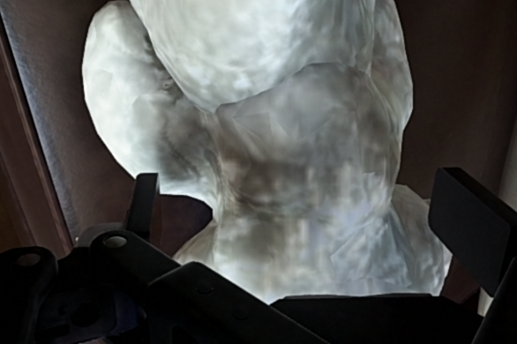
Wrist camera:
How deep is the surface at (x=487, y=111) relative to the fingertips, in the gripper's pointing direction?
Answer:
13.8 cm.
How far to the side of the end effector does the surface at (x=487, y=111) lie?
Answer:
Right: 14.8 cm.
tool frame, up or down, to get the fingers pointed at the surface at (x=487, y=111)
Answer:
Down.
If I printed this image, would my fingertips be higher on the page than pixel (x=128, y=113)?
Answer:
No.
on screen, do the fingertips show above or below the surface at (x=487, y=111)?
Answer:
Below.
